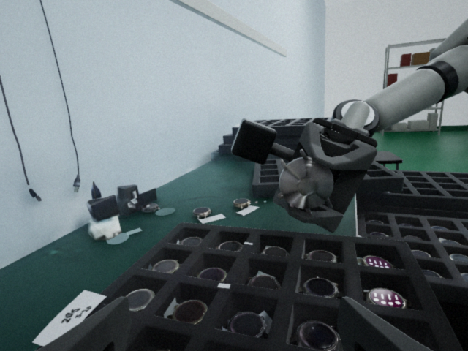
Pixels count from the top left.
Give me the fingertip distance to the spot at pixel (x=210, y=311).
roughly 216 millimetres
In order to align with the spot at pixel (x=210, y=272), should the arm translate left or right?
left
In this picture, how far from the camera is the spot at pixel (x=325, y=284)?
roughly 345 millimetres
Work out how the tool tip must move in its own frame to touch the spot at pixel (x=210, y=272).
left: 32 millimetres; down: 165 millimetres; forward: 240 millimetres
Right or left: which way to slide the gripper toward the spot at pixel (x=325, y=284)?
right
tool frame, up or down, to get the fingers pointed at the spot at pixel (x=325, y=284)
down
